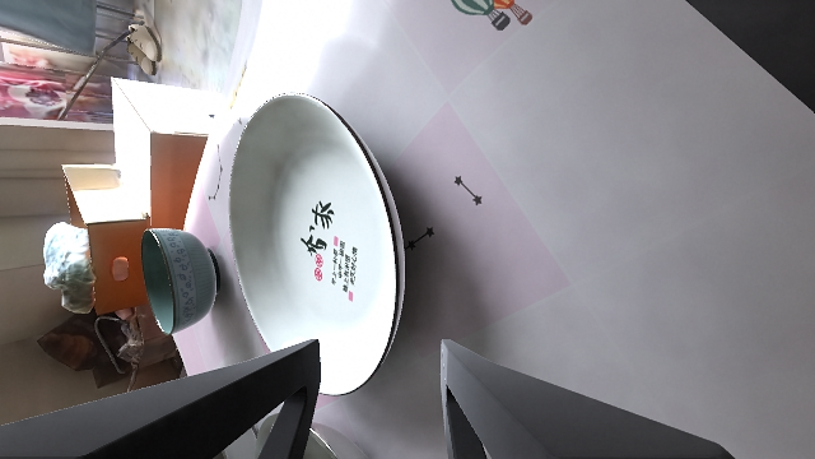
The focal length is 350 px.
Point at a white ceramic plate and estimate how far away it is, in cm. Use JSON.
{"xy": [340, 293], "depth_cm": 22.4}
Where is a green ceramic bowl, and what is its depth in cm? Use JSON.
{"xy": [184, 284], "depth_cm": 33.0}
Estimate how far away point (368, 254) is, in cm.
20.0
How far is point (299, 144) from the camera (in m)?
0.225
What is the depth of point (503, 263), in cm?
15.1
